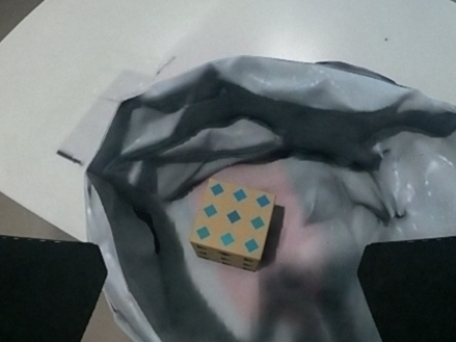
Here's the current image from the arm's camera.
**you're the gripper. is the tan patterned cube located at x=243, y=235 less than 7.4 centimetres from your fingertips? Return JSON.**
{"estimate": false}

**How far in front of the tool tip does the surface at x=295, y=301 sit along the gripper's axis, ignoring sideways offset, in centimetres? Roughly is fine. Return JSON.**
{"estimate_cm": 11}

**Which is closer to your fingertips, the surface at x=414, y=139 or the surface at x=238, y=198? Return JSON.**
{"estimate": "surface at x=238, y=198"}

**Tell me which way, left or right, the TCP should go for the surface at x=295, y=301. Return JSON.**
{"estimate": "right"}

